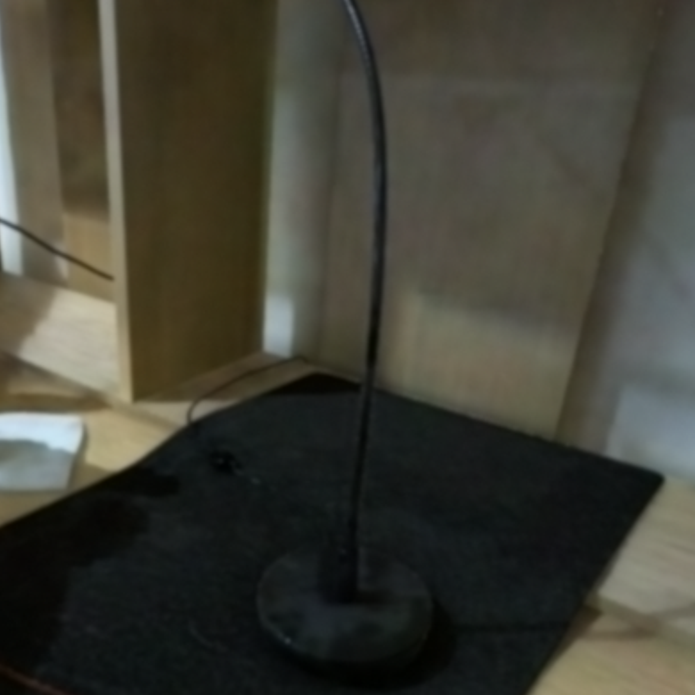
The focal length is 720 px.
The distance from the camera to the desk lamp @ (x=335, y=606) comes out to forty-eight centimetres.
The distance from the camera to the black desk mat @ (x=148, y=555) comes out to fifty-four centimetres.
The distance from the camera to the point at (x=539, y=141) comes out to seventy-three centimetres.
